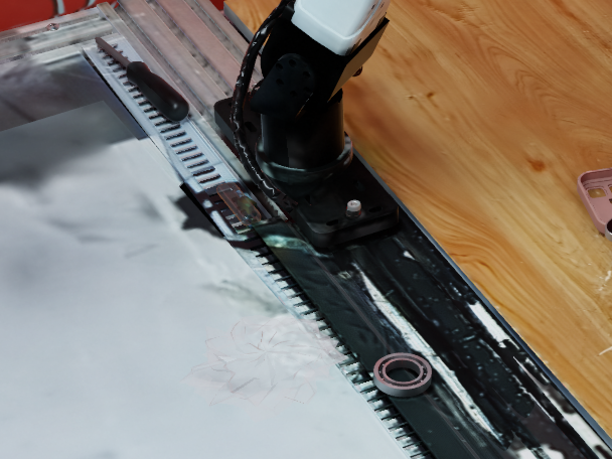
dist the black screwdriver at (x=162, y=91) to the spot at (x=100, y=314) (feet): 0.9
camera-to-black screwdriver at (x=162, y=91) distance (feet): 7.3
the spot at (x=143, y=191) distance from viewpoint (feet): 7.0
dist the spot at (x=198, y=430) to the ball bearing at (x=379, y=368) (feet): 0.5
the spot at (x=480, y=223) → the spot at (x=507, y=5) length (feet): 1.0
the spot at (x=143, y=191) to the spot at (x=599, y=107) dist (feet): 1.2
